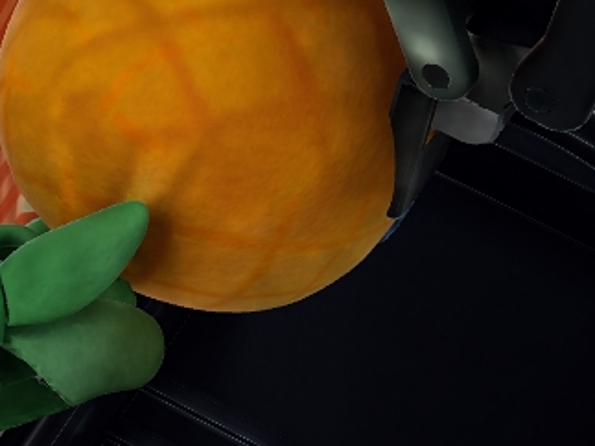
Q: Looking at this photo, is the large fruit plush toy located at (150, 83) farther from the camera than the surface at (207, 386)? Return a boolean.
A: false
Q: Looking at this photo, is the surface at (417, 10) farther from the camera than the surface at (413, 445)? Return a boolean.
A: false
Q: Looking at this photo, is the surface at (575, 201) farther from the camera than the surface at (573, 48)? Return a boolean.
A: true
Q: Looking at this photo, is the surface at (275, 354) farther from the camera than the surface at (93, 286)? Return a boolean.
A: true
